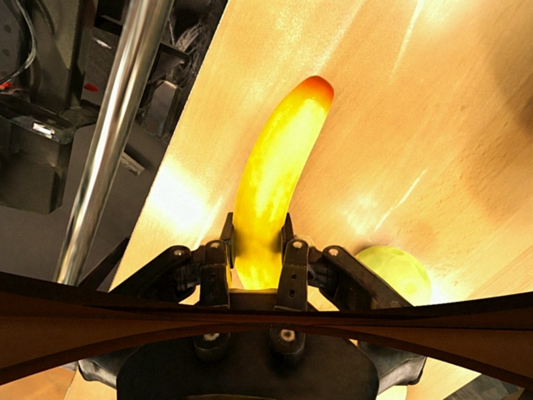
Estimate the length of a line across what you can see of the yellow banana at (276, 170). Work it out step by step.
Real size ~ 13.3 cm
Edges: (243, 286), (304, 79)
Apparent size = sqrt((304 - 243)**2 + (286 - 79)**2) = 216 px
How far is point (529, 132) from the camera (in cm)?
18.9
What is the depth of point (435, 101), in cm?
17.9
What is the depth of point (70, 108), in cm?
31.4
